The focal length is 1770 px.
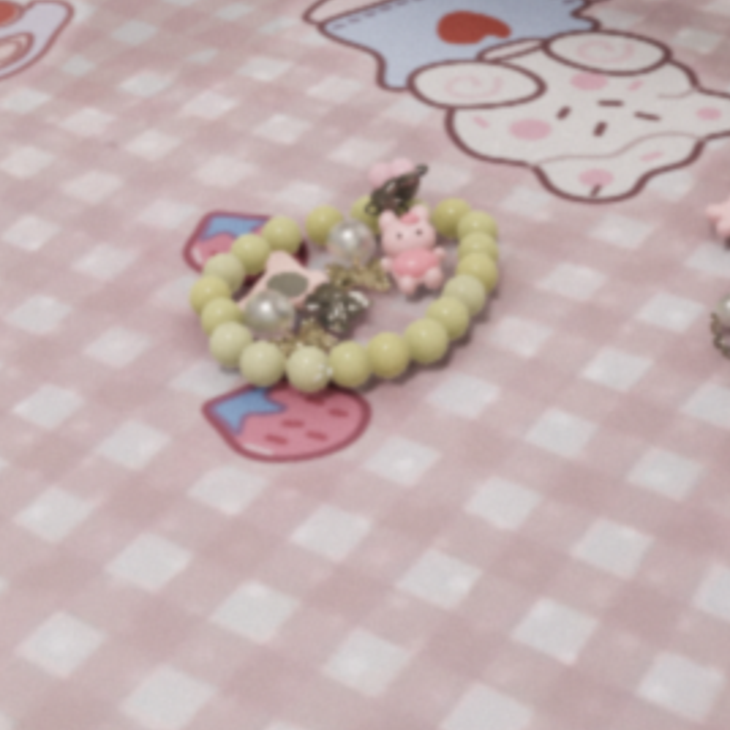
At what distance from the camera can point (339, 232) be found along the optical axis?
41.1 cm

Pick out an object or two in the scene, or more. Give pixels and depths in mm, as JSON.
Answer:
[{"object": "pale yellow bead bracelet", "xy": [385, 352], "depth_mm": 378}, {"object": "shiny pearly bead", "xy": [341, 243], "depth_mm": 410}]

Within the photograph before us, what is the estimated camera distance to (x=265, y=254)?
0.412m

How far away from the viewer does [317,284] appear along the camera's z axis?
40.5 centimetres

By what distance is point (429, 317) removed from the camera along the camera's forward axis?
38.9cm

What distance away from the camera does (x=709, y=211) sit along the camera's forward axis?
41.9 cm

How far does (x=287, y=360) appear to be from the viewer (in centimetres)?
38.5
